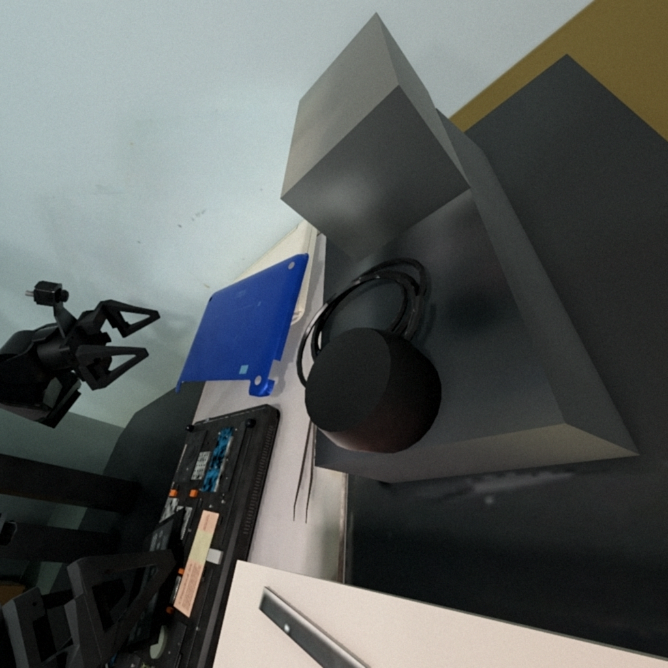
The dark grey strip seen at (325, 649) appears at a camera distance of 4.8 in.
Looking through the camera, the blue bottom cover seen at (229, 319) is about 18.3 in away.
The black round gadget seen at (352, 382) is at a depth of 6.1 in.
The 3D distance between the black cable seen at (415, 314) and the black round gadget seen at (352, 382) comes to 1.8 in.
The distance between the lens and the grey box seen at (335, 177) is 8.2 in.
